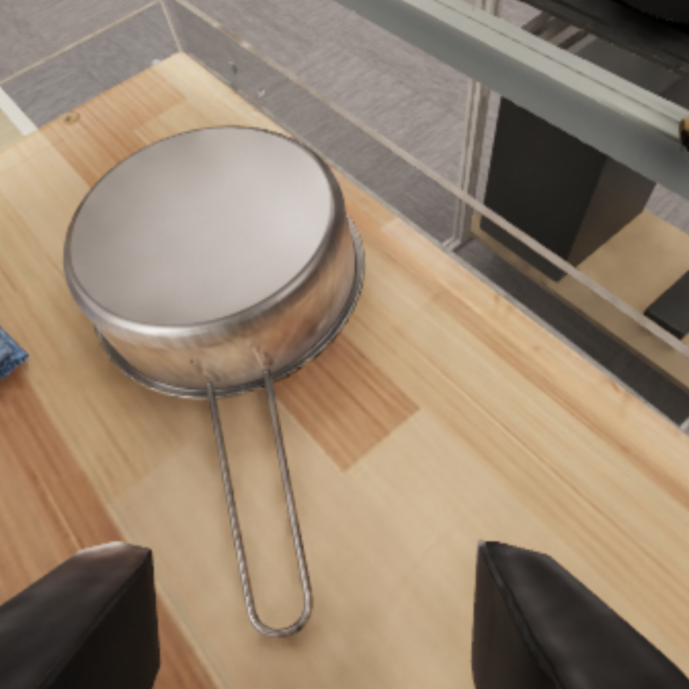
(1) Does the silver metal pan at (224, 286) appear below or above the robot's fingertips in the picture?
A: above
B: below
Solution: A
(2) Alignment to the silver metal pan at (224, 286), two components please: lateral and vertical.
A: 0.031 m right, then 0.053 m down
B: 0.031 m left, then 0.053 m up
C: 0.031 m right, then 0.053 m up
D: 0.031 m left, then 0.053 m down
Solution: B
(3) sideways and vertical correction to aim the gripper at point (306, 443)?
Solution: 0.008 m left, then 0.006 m up.
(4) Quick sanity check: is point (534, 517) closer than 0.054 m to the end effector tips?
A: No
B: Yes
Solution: A
